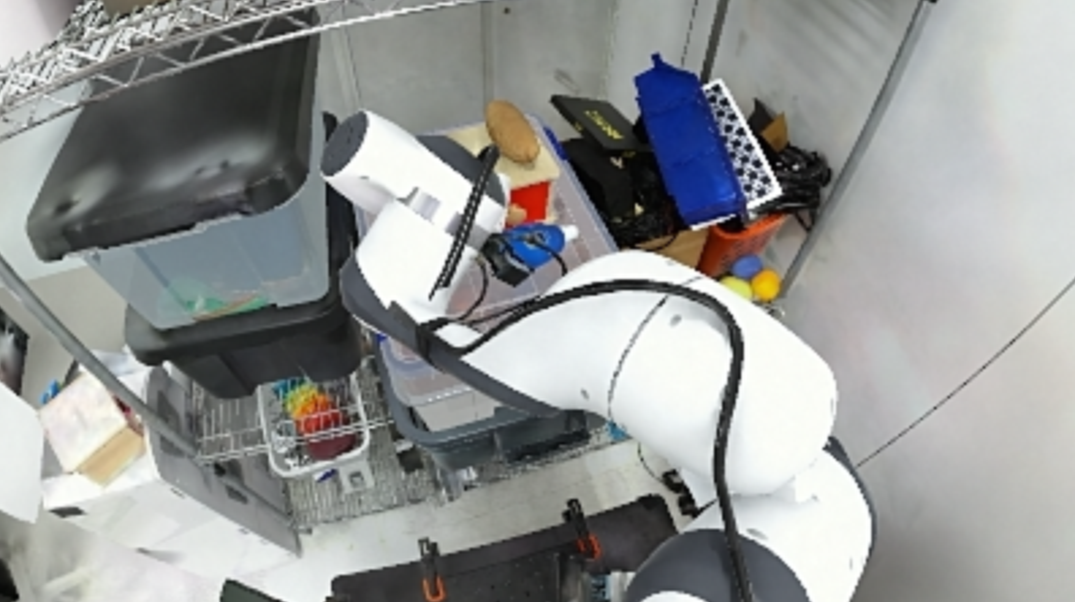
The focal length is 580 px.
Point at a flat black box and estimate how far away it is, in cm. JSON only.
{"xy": [601, 123], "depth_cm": 122.0}
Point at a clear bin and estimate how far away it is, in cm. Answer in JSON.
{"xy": [161, 286], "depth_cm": 72.3}
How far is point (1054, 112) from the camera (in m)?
0.57
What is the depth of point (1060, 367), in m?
0.64
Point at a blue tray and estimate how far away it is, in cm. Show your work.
Location: (674, 142)
Edge pixels: (654, 155), (718, 131)
Size in pixels = sqrt((718 - 654)^2 + (155 - 131)^2) = 68 px
Actual size: about 13.2 cm
Distance from the camera = focal length * actual size / size in pixels = 580 * 13.2 / 68 = 112.6 cm
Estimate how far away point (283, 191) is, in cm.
63.5
